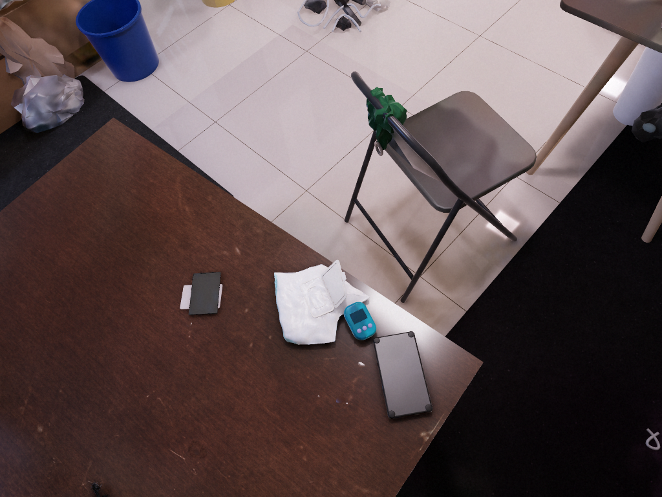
Seen from the camera, of the blue timer at (353, 314) and the folding chair at (438, 154) the further one is the folding chair.
Judging by eye, the dark rectangular slab at (203, 293) is 107 cm from the camera.
When the spot at (378, 284) and the spot at (348, 312) are compared by camera distance, the farther is the spot at (378, 284).
